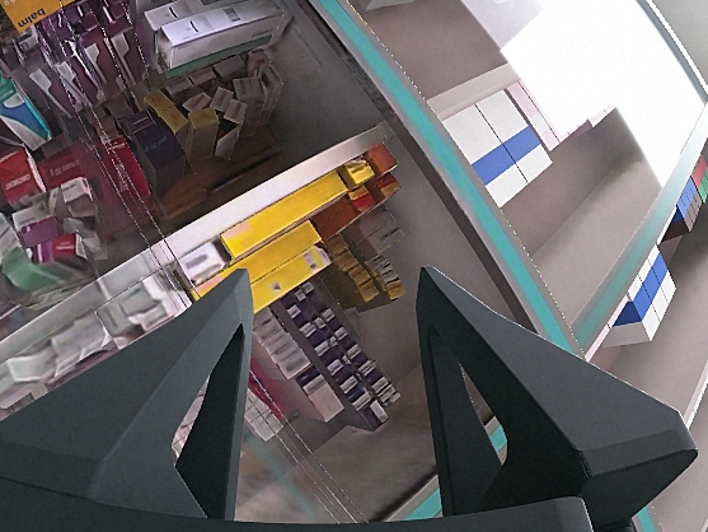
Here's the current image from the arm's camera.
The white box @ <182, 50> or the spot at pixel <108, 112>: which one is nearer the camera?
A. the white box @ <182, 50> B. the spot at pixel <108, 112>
A.
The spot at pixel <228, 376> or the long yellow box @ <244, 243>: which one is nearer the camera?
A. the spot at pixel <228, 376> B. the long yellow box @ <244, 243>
A.
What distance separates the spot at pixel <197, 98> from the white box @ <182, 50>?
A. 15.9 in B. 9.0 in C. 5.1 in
C.
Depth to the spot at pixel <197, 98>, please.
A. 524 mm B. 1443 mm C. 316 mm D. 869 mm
A.
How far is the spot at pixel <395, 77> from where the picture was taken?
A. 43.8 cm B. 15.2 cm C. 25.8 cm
A.
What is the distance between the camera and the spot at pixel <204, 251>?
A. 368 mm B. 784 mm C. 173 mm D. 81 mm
A.
